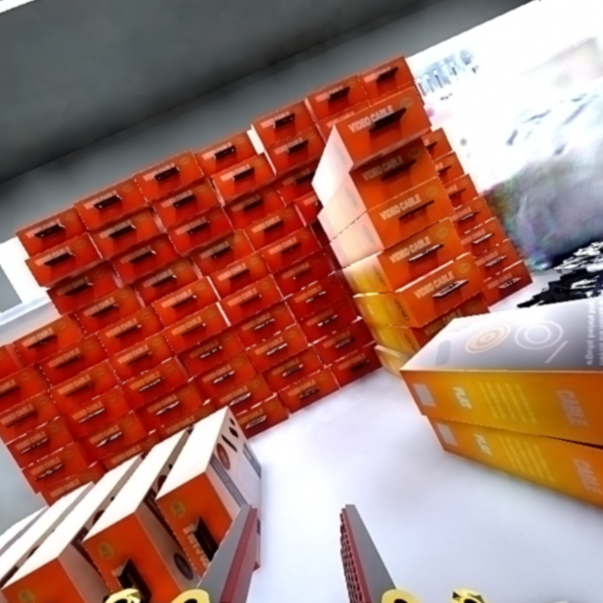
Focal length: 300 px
Input: am i right that the video cable box located at 434,301 is further from camera than the spot at pixel 478,247
Output: No.
Input: Report the depth value at the spot at pixel 110,510. I need it in centimetres. Answer in a sentence.
Output: That's 26.6 cm.
Input: how far apart the orange box located at 502,361 and the spot at pixel 598,303
I need it in centimetres. Tell me briefly.
Output: Somewhere around 8.1 cm.
